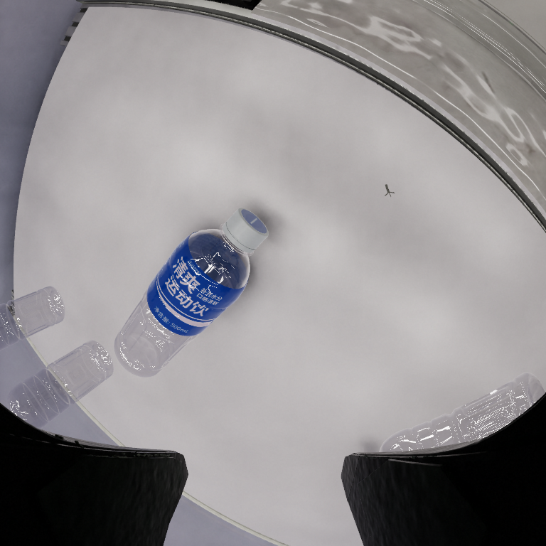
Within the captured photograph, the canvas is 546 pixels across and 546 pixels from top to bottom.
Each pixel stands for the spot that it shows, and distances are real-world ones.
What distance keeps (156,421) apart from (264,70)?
0.485m

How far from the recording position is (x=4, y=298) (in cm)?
48.1

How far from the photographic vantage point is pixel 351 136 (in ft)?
0.637

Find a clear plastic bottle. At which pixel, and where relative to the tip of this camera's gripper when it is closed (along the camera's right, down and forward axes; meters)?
[173,312], offset (-0.075, -0.032, 0.122)

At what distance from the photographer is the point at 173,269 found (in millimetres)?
197

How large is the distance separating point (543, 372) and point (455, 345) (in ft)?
0.453

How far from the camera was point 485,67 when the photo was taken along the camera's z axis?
130mm

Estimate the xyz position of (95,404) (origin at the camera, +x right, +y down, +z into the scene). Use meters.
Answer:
(-0.356, 0.265, 0.426)

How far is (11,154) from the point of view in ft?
1.074

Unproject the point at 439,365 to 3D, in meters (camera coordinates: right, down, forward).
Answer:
(0.160, 0.089, 0.219)

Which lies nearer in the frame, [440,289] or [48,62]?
[440,289]

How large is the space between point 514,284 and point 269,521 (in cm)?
56.1

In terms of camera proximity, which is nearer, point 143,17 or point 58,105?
point 143,17

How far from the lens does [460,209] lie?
183 millimetres

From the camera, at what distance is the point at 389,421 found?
0.249m

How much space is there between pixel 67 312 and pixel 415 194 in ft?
1.663

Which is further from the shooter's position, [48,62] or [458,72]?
[48,62]

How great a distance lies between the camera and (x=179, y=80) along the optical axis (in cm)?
21.9
